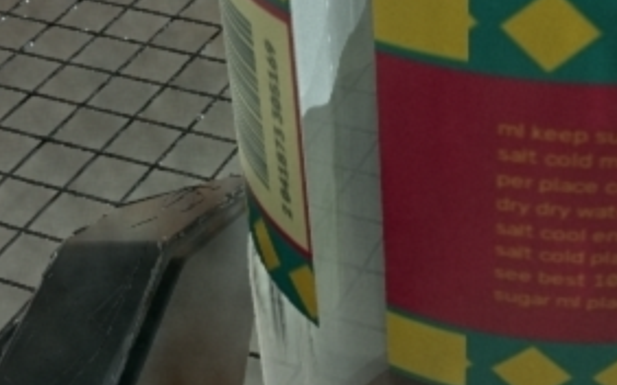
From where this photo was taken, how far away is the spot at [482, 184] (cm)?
6.9 centimetres.

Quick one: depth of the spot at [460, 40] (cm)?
The depth is 6.4 centimetres.

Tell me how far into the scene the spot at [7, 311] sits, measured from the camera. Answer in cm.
Approximately 22.2 centimetres.

